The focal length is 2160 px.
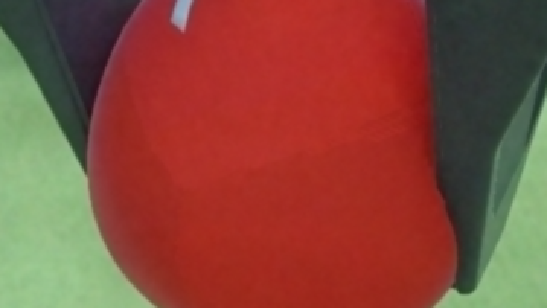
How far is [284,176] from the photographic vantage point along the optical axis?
242 mm

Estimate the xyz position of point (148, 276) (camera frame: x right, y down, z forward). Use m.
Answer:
(-0.015, 0.015, 0.258)

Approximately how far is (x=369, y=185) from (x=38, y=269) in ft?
0.344

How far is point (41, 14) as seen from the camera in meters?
0.256

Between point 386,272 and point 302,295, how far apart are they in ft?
0.033

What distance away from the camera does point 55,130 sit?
1.167 ft

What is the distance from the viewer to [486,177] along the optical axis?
0.800 feet

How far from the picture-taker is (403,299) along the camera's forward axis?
0.832 feet

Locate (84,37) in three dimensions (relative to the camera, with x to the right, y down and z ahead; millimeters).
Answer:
(-23, -14, 264)

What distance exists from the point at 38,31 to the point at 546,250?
103 millimetres

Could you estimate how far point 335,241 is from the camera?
0.805ft

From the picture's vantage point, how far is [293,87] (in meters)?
0.243

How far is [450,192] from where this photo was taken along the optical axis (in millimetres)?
248
